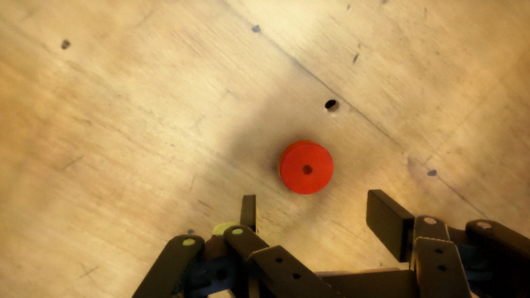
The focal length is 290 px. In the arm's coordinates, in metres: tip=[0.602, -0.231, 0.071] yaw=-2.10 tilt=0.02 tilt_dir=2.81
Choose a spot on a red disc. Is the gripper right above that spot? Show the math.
Red disc: at (286, 168)
Going straight down, the gripper lands at: (301, 183)
Error right in the picture: about -0.010 m
Error up in the picture: about 0.011 m
Picture right, in the arm's axes = (cos(yaw), sin(yaw)) = (cos(-2.10), sin(-2.10)) = (-0.505, -0.863)
Picture up, in the arm's axes = (-sin(yaw), cos(yaw)) = (0.863, -0.505)
Move = error right * picture right + error up * picture up = -0.010 * (-0.505, -0.863) + 0.011 * (0.863, -0.505) = (0.015, 0.003) m
Goal = tip + move = (0.602, -0.231) + (0.015, 0.003) = (0.617, -0.228) m
Length of the move = sqrt(0.015^2 + 0.003^2) = 0.015 m
Lined up (within 0.02 m)? 0.015 < 0.02, so yes
